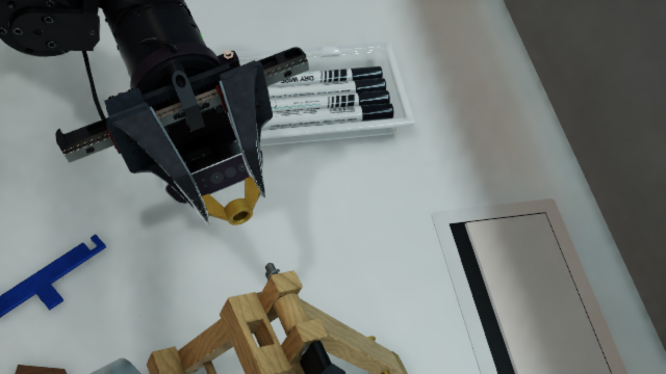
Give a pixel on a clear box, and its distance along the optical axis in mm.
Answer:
(319, 54), 753 mm

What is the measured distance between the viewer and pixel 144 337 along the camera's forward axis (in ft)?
1.98

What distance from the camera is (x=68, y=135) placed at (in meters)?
0.51

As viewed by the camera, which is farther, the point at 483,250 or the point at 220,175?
the point at 483,250

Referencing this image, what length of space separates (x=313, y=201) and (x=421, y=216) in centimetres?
9.7

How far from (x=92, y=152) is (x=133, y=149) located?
0.089 ft

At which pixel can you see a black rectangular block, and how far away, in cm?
(317, 361), 41.3 cm

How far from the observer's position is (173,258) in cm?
64.6

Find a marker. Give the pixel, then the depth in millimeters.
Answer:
(333, 102), 738 millimeters

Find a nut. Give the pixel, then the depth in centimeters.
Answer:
(240,214), 47.9 centimeters

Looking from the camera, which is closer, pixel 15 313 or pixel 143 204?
pixel 15 313

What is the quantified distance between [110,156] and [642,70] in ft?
1.49

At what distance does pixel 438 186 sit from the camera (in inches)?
28.05

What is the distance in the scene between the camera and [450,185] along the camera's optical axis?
71.4cm

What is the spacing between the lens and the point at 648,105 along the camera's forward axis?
0.60m

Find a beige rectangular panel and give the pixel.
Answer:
(524, 287)

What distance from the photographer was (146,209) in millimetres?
671

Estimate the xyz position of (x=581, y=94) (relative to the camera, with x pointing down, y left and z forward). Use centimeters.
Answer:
(-8.3, -22.2, 69.8)

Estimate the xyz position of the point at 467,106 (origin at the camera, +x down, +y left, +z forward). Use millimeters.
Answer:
(-80, -133, 773)

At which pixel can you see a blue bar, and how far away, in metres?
(71, 262), 0.631 metres

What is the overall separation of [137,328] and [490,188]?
334 millimetres

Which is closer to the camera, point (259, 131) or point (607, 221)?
point (259, 131)

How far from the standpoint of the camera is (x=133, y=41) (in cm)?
52.4
